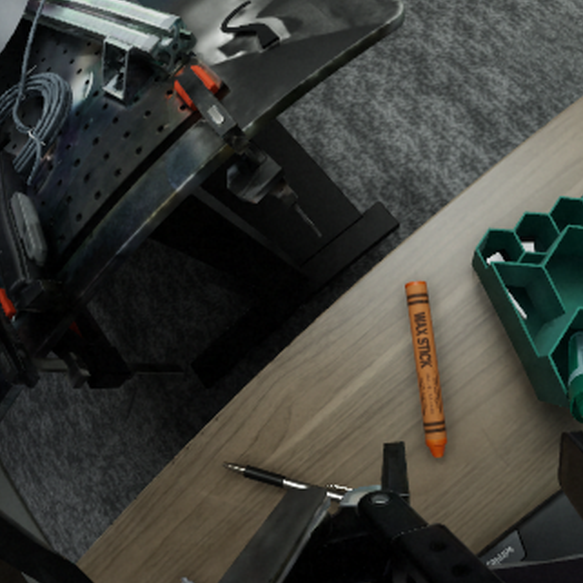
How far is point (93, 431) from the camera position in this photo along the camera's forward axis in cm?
125.8

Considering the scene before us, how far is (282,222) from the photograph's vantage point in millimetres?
1130

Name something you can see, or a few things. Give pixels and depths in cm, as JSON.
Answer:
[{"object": "orange cylinder", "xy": [418, 293], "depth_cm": 30.7}]

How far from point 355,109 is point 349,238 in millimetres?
358

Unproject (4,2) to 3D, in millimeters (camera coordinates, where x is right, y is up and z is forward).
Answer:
(-312, 311, 397)

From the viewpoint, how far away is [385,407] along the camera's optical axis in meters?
0.315

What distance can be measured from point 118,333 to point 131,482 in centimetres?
39.8

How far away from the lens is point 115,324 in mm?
1282

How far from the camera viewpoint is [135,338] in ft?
4.113

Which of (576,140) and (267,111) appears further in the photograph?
(267,111)

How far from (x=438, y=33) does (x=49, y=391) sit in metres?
1.473

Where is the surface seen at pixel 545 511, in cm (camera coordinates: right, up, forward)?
(16.1, -13.9, 25.6)

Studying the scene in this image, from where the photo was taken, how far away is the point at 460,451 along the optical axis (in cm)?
29.5

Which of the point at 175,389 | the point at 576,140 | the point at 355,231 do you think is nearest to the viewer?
the point at 576,140

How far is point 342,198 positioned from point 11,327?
0.823 m

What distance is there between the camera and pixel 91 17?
1.307 ft

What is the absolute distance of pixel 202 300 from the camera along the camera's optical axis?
120.8cm

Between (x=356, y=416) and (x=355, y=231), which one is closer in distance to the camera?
(x=356, y=416)
